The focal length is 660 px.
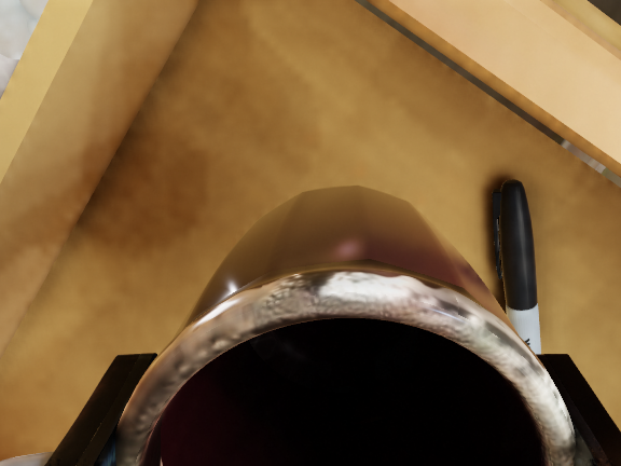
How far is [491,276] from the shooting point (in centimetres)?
25.7

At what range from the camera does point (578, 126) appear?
112 millimetres

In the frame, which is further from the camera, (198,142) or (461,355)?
(198,142)

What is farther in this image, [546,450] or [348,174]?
[348,174]

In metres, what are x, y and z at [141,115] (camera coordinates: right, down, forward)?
(-0.060, -0.042, 0.241)

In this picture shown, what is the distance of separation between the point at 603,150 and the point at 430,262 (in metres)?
0.036

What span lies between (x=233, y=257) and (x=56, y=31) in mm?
55

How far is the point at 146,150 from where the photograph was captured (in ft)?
0.805

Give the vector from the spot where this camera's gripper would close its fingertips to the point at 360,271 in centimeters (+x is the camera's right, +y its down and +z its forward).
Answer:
(0.1, -2.3, -3.6)

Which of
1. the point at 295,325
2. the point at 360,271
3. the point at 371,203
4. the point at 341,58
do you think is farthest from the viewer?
the point at 341,58

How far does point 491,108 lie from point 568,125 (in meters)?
0.128

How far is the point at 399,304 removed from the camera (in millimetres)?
91

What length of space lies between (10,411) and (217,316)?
0.754 ft

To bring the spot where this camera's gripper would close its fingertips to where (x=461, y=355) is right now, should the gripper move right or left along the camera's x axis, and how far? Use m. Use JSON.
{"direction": "right", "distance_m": 0.030}

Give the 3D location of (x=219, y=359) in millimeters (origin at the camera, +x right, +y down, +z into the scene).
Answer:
(-22, 30, 161)

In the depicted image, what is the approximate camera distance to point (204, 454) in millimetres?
140

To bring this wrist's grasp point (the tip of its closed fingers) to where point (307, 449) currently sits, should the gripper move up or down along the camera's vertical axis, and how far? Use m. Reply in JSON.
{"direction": "down", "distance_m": 0.025}

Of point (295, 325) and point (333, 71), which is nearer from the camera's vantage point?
point (295, 325)

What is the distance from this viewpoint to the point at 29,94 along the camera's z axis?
0.436 ft

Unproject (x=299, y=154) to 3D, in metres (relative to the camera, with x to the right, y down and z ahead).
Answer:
(-0.004, -0.029, 0.244)

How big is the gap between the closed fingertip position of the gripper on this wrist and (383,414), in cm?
4.6

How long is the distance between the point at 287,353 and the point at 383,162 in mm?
90

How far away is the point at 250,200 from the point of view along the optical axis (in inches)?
9.85

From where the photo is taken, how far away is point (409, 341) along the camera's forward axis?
0.182 meters

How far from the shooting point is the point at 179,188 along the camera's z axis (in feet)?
0.819

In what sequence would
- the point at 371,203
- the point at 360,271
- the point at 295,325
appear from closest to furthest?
the point at 360,271 < the point at 371,203 < the point at 295,325

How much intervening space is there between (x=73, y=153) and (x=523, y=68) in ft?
0.413
